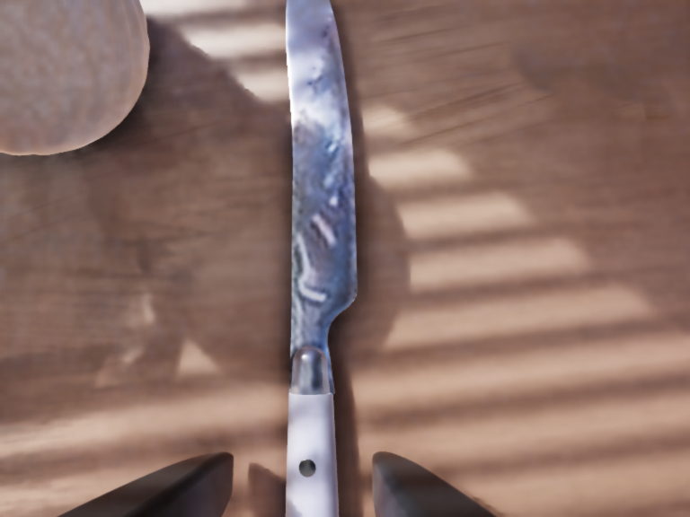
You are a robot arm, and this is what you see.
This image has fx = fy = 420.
Prompt: fingertips to point (9, 302) under 8 cm? Reply YES or NO.
Response: NO

Prompt: What forward advance puts the fingertips level with point (393, 206)? Tell me briefly.
Response: Roughly 0.5 cm ahead of the tips.

Prompt: how much to nudge the hand left or right for point (393, 206)
Tell me briefly.
Response: Close to 2.9 cm to the right.

Prompt: How far do I need to slide sideways to line up with point (497, 453)? Tell me briefly.
Response: 6.0 cm to the right, approximately.

Prompt: Find how much point (393, 206) is above or below the end effector axis, per the wrist camera. Tell me briefly.
Response: Target offset 8.2 cm up.

